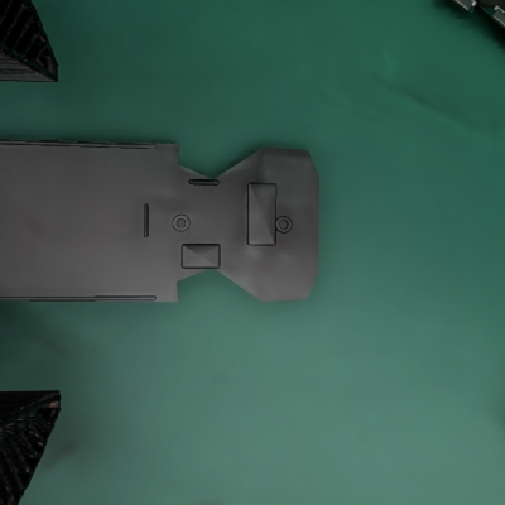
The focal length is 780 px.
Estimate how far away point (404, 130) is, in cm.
24.3
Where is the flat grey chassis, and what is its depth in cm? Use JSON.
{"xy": [4, 239], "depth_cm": 21.8}
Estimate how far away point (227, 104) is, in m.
0.233
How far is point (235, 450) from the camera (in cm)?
23.5
